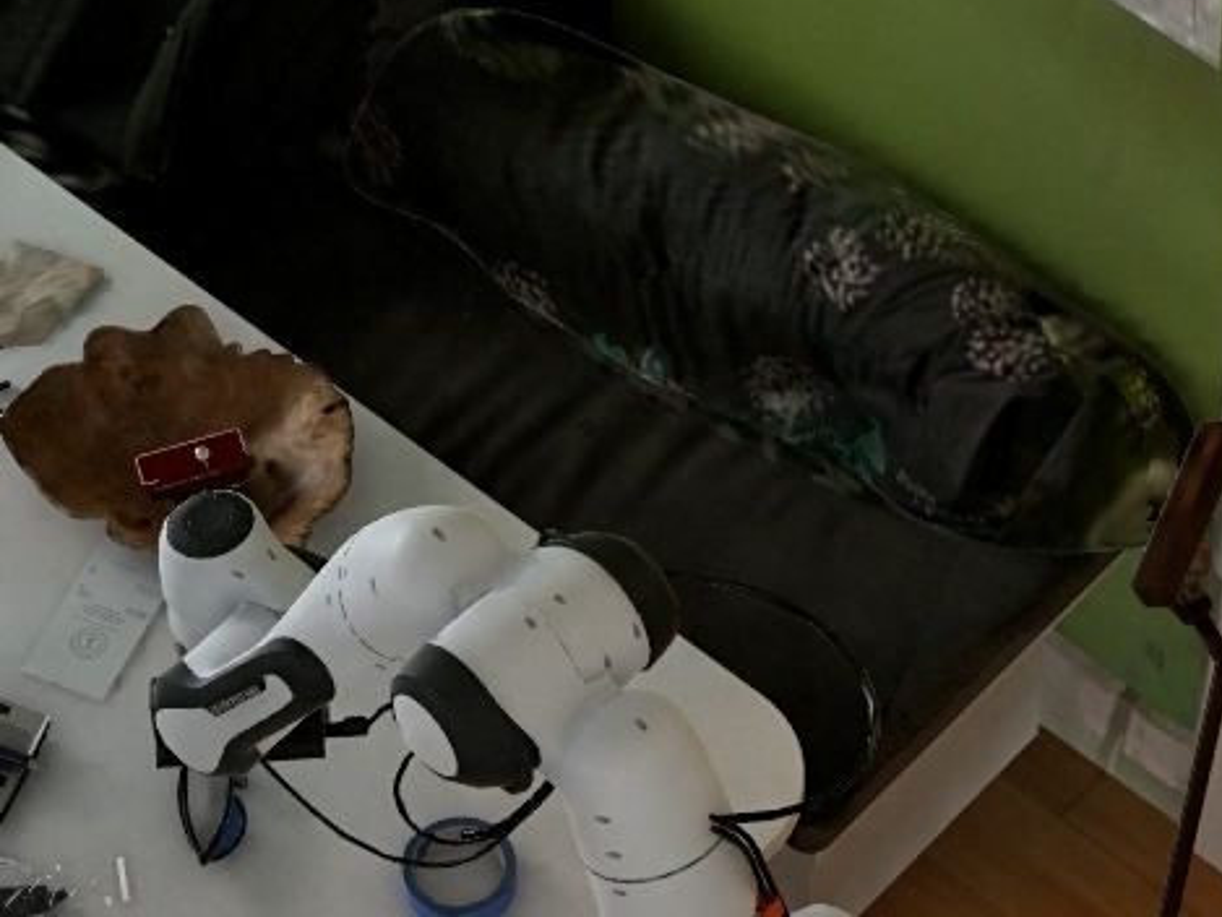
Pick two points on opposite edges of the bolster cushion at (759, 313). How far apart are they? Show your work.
True size: about 27.4 cm
Edges: (712, 406), (842, 151)
Apparent size = sqrt((842 - 712)^2 + (406 - 151)^2) = 286 px
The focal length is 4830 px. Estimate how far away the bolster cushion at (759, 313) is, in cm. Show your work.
Depth = focal length * true size / apparent size = 4830 * 27.4 / 286 = 462.7 cm
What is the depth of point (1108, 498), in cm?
438.7
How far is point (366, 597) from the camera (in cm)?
343.0
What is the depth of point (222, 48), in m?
4.592
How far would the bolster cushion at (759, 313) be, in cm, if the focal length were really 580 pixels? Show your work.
Depth = focal length * true size / apparent size = 580 * 27.4 / 286 = 55.6 cm
